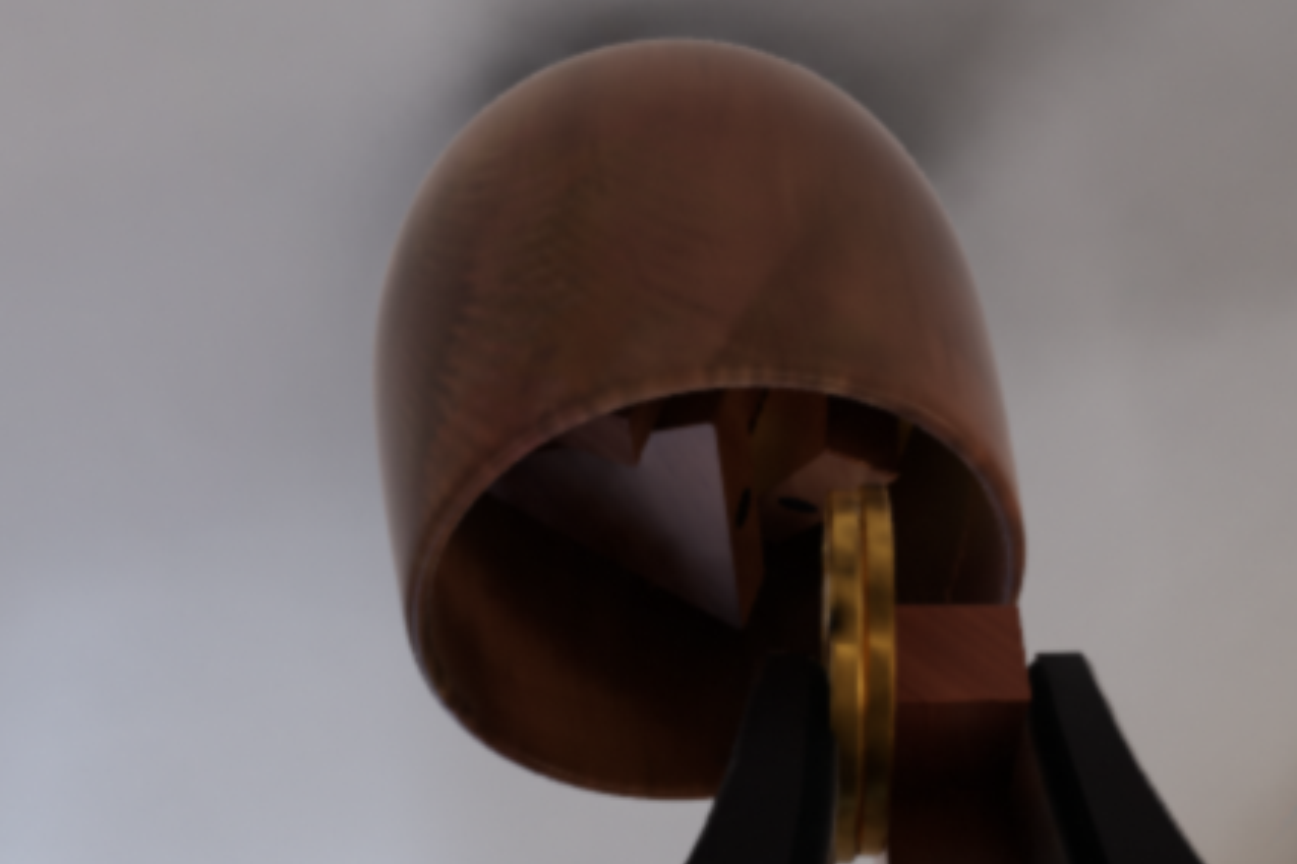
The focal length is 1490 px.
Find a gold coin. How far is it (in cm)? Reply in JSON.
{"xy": [874, 569], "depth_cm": 12.4}
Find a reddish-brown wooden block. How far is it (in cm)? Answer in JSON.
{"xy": [947, 844], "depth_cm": 12.8}
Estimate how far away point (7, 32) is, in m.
0.17
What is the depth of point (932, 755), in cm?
13.0
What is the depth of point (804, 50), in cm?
19.5
